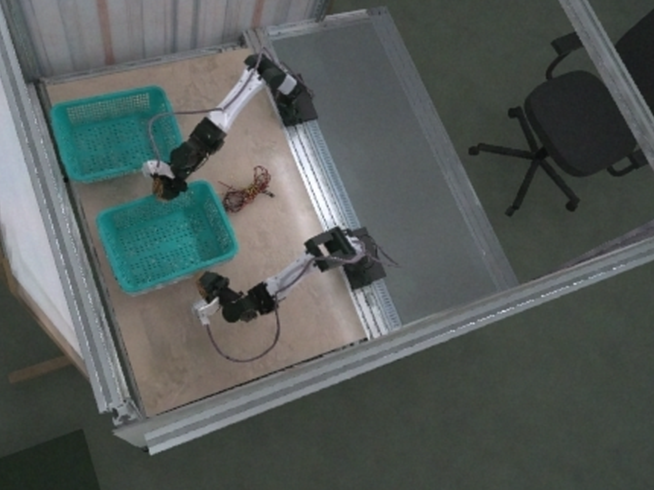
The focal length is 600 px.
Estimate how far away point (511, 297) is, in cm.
97.8
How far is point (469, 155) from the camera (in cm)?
311.9
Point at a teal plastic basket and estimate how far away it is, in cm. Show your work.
Location: (119, 265)
Edges: (106, 256), (225, 213)
Apparent size = sqrt((225 - 106)^2 + (256 - 213)^2) = 127 px
Real size ≈ 36.0 cm
Depth = focal length * real size / apparent size = 600 * 36.0 / 127 = 170.1 cm
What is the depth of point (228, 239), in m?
1.76
